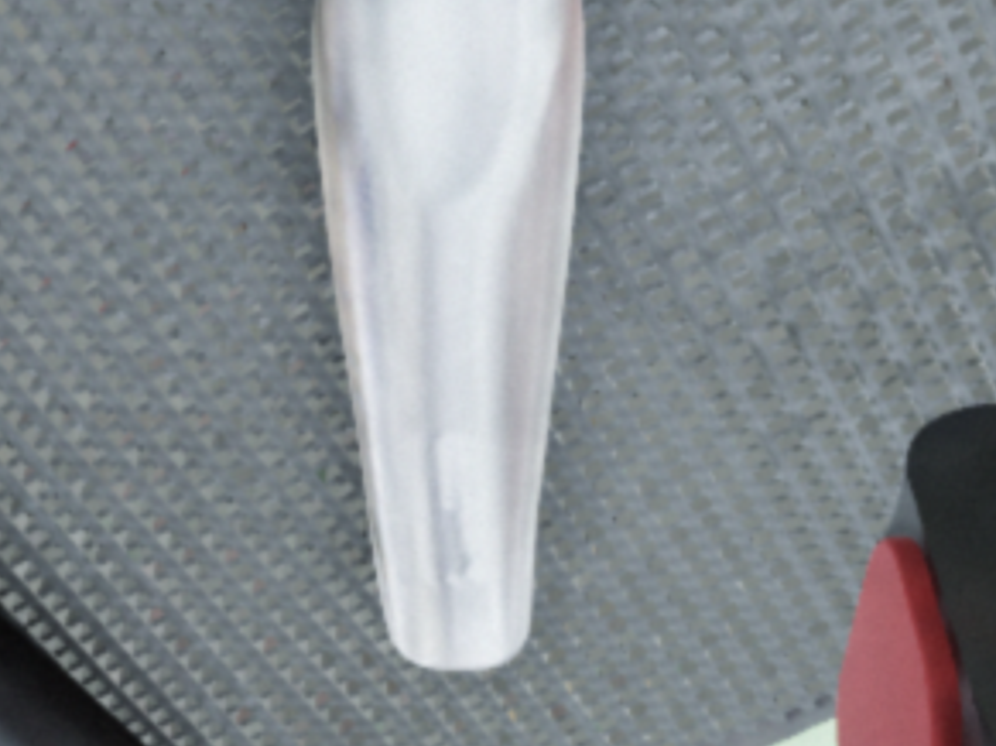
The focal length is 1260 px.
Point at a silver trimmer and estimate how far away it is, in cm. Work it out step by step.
Pixel: (491, 145)
Opposite edges: (318, 153), (577, 153)
Apparent size = 577 - 318 = 259 px
True size ~ 3.4 cm
Distance from the camera = focal length * true size / apparent size = 1260 * 3.4 / 259 = 16.5 cm
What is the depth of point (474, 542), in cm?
19.8
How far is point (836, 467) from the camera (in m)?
0.227
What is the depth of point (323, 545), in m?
0.233
